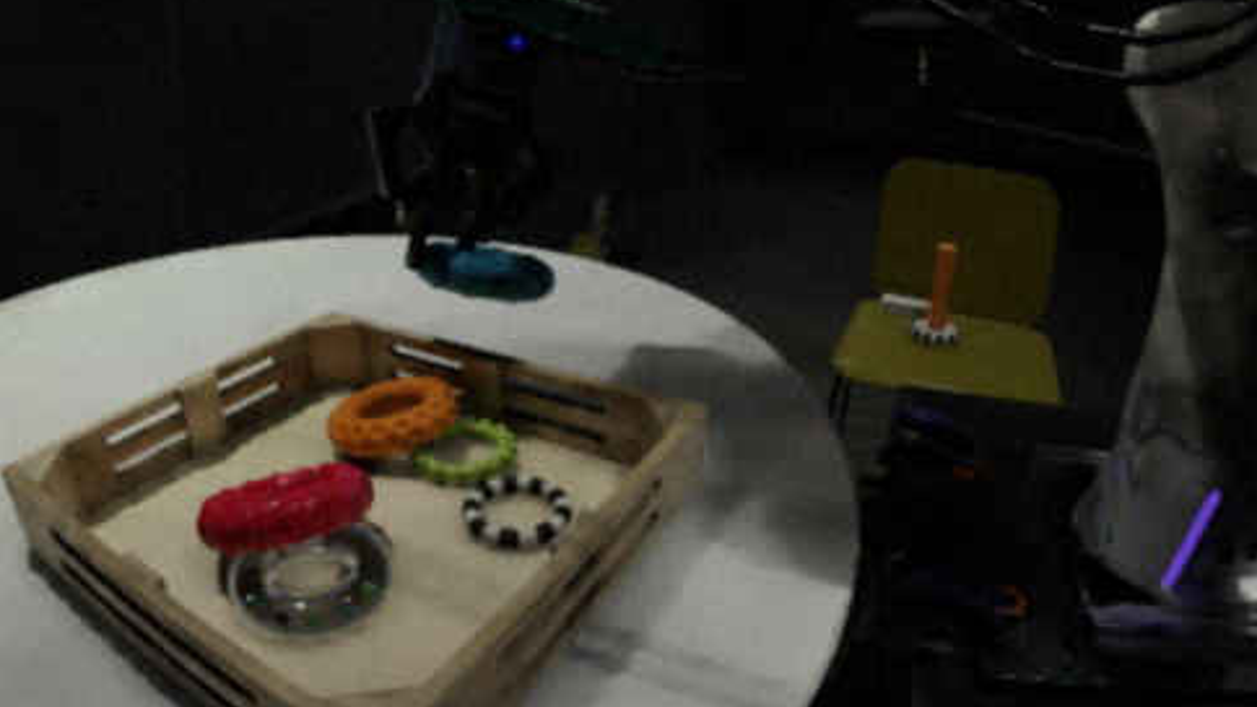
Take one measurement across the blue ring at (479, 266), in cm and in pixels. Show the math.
Actual size ≈ 8.9 cm
Opposite edges: (421, 264), (555, 282)
Size in pixels = sqrt((555 - 421)^2 + (282 - 264)^2) = 135 px
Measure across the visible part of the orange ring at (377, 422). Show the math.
Actual size ≈ 8.7 cm
Opposite edges: (330, 438), (459, 395)
Size in pixels = sqrt((459 - 330)^2 + (438 - 395)^2) = 136 px
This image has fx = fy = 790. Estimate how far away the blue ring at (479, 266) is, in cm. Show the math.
Depth = focal length * actual size / size in pixels = 790 * 8.9 / 135 = 52.1 cm
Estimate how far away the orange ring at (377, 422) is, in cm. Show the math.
Depth = focal length * actual size / size in pixels = 790 * 8.7 / 136 = 50.5 cm
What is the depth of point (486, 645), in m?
0.270
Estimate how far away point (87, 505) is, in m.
0.421
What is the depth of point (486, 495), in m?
0.437
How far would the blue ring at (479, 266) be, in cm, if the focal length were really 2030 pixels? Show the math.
Depth = focal length * actual size / size in pixels = 2030 * 8.9 / 135 = 133.8 cm
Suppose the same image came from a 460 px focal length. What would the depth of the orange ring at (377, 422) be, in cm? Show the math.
Depth = focal length * actual size / size in pixels = 460 * 8.7 / 136 = 29.4 cm
